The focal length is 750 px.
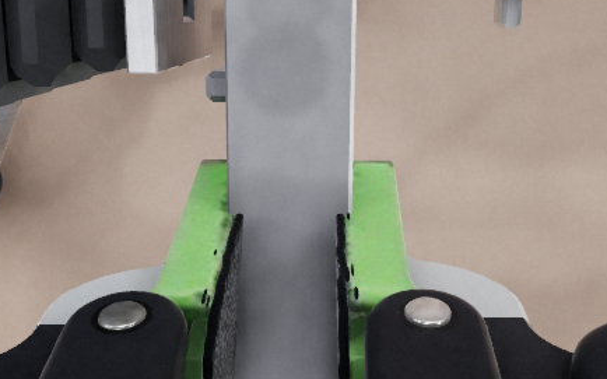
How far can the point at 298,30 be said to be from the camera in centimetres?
9.1

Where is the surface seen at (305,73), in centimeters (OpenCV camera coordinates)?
(0.0, -1.4, 9.2)

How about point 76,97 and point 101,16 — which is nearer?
point 101,16

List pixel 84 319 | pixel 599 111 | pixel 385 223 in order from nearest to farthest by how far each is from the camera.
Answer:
pixel 84 319 → pixel 385 223 → pixel 599 111

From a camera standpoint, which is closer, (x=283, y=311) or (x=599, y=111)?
(x=283, y=311)

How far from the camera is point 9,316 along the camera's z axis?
29.6cm

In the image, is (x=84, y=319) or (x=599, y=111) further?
(x=599, y=111)

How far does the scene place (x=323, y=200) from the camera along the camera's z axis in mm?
96

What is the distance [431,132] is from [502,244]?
0.051 metres

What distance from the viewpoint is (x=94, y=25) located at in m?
0.097

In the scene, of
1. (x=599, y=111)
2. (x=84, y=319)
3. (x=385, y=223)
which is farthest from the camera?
(x=599, y=111)

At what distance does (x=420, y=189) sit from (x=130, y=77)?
0.113 m

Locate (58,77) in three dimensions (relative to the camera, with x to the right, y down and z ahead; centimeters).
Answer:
(-3.2, -1.5, 10.0)

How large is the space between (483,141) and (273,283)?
0.189 meters

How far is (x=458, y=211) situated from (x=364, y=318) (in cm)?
20.7

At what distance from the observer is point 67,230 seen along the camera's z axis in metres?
0.287

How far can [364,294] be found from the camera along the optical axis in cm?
7.9

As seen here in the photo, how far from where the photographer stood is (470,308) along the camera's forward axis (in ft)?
0.240

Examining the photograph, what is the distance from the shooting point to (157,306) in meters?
0.074

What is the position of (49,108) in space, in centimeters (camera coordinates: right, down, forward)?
(-9.2, -3.0, 27.6)

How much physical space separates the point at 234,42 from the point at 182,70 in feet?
0.604

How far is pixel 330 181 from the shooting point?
9.5 cm

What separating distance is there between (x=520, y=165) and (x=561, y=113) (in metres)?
0.023
